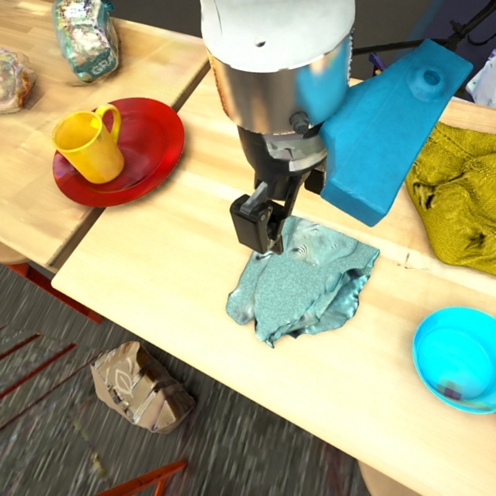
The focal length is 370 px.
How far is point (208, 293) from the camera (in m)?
0.569
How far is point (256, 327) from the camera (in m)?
0.519
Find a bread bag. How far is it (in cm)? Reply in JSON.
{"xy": [90, 36], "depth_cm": 76.2}
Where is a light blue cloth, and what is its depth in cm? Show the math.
Pixel: (325, 282)
Edge pixels: (246, 264), (356, 311)
Apparent size = √((356 − 246)² + (311 − 264)²) = 120 px
Actual size ≈ 17.4 cm
Depth = focal length × actual size / apparent size = 370 × 17.4 / 120 = 53.6 cm
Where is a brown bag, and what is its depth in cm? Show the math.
Pixel: (139, 395)
Edge pixels: (101, 352), (175, 427)
Apparent size = √((175 − 101)² + (427 − 352)²) = 105 px
Actual size ≈ 39.0 cm
Depth = focal length × actual size / apparent size = 370 × 39.0 / 105 = 137.4 cm
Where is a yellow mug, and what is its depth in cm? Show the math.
Pixel: (94, 160)
Edge pixels: (80, 111), (102, 183)
Apparent size = √((102 − 80)² + (183 − 111)²) = 75 px
Actual size ≈ 12.7 cm
Depth = focal length × actual size / apparent size = 370 × 12.7 / 75 = 62.7 cm
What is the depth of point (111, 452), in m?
1.380
